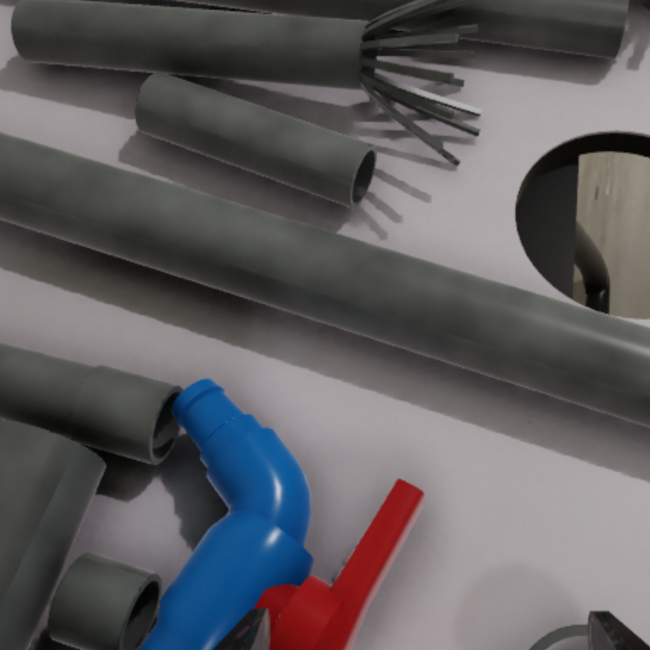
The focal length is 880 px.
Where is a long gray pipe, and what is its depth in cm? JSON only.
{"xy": [419, 293], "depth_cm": 24.2}
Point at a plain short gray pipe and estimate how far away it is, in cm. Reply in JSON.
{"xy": [208, 129], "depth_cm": 28.0}
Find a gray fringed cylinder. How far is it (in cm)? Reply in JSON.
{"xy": [269, 55], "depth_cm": 28.2}
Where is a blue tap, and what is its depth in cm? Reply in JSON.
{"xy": [275, 482], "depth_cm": 21.8}
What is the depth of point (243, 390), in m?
0.257
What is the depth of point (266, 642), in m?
0.135
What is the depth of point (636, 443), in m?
0.249
